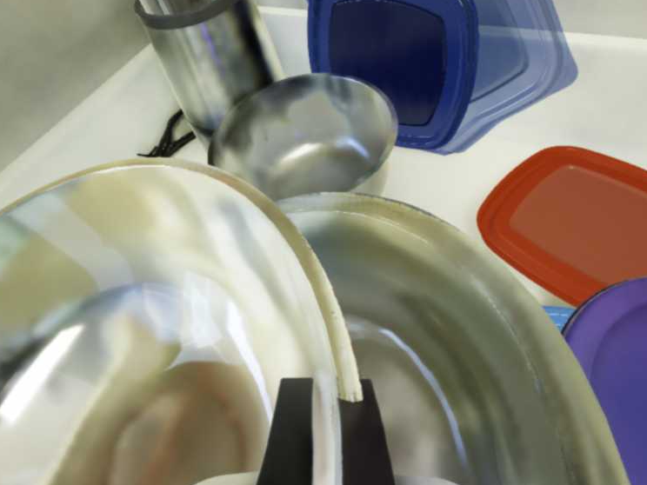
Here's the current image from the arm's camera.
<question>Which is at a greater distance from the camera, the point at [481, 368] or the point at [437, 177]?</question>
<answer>point at [437, 177]</answer>
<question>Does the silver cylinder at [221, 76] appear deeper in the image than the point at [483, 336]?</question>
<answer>Yep.</answer>
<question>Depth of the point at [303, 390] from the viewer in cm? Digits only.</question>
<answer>7.3</answer>
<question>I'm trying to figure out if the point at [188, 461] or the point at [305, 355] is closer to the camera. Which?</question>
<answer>point at [305, 355]</answer>
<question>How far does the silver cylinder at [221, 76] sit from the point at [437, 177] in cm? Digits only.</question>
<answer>23.3</answer>
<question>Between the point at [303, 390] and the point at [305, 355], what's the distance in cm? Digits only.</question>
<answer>5.6</answer>
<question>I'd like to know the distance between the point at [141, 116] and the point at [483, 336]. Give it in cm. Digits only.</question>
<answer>42.0</answer>
